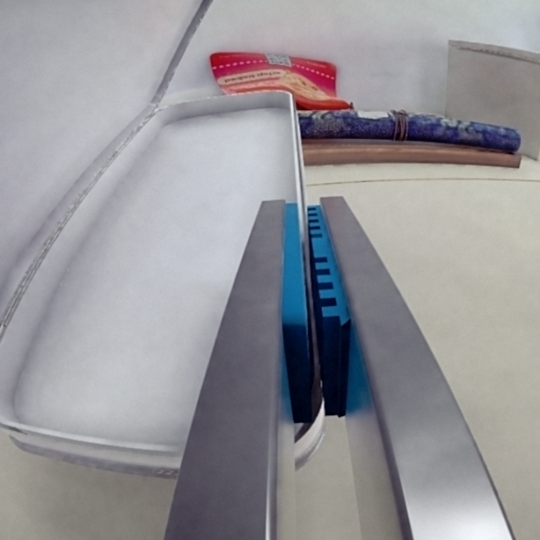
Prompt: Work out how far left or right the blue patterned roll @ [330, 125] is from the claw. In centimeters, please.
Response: right by 4.6

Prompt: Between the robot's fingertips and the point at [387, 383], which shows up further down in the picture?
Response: the point at [387, 383]

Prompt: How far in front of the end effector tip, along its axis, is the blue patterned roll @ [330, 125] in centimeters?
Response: 34.8

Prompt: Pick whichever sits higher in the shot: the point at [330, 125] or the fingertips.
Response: the point at [330, 125]

